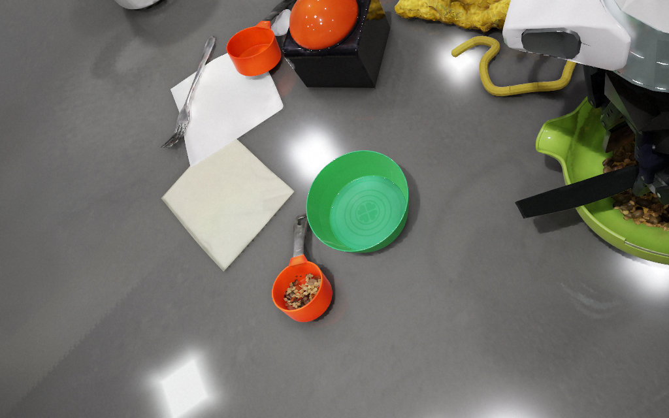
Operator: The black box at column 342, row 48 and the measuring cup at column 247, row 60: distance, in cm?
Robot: 16.0 cm
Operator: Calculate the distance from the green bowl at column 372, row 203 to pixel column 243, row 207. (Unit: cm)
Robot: 17.9 cm
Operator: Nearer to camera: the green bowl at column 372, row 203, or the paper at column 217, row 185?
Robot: the green bowl
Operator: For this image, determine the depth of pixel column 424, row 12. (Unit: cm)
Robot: 65.5 cm
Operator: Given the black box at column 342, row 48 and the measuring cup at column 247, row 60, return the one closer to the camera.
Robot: the black box
